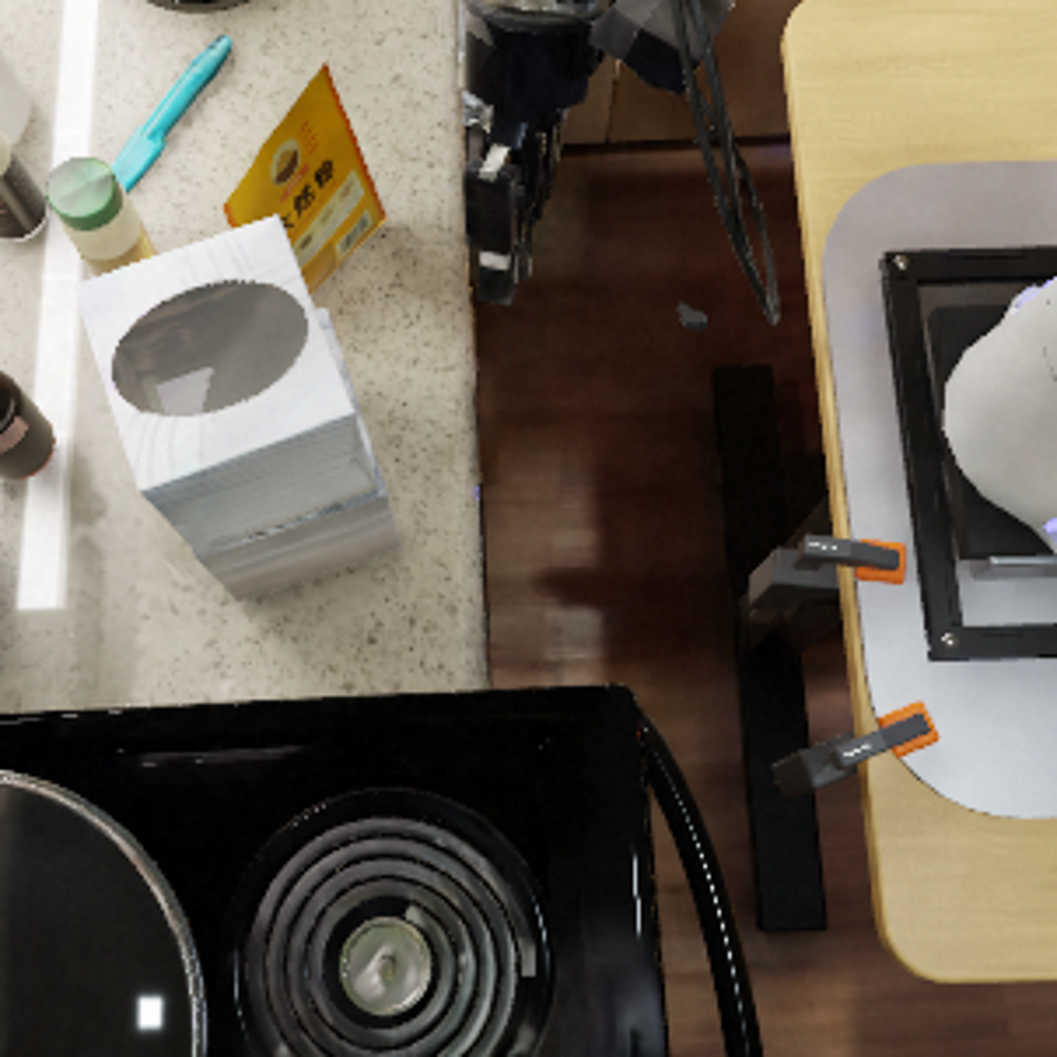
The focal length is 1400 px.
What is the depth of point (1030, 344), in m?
0.805
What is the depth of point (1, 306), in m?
0.949
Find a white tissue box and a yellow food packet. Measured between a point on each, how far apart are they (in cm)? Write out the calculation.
White tissue box: at (211, 372), depth ≈ 65.9 cm
Yellow food packet: at (313, 190), depth ≈ 87.4 cm
Difference across the image ≈ 12.0 cm
Depth difference = 87.4 - 65.9 = 21.5 cm
Distance = sqrt(difference across the image^2 + depth difference^2) = sqrt(12.0^2 + 21.5^2) = 24.6 cm
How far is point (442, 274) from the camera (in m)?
0.954
